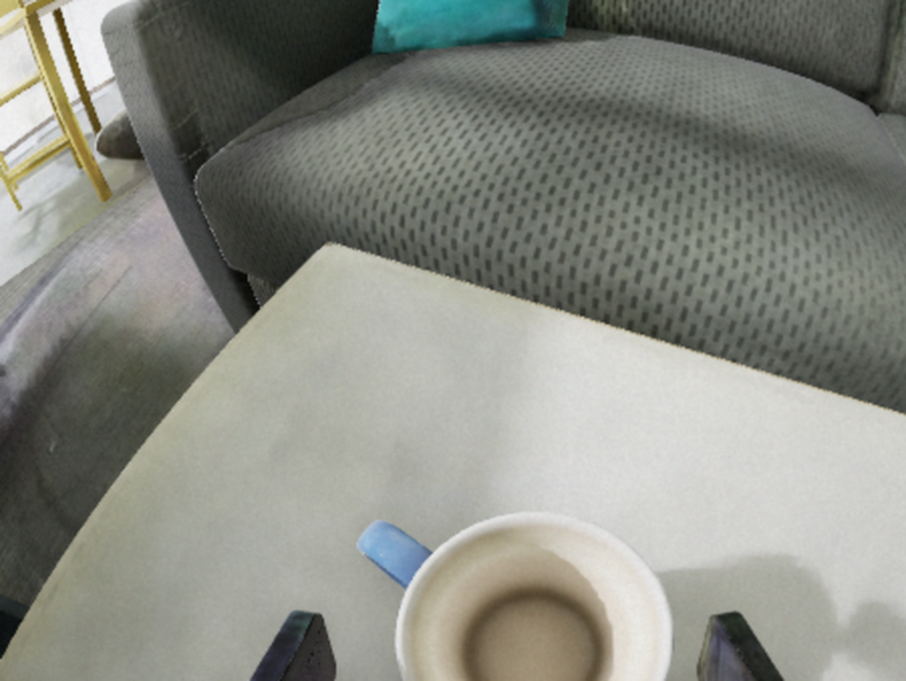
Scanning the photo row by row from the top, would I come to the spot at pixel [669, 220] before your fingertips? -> Yes
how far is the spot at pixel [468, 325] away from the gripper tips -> About 6.3 in
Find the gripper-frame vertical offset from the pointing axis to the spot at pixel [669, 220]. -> 4.6 in up
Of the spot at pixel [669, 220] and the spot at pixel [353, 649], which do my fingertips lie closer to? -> The spot at pixel [353, 649]
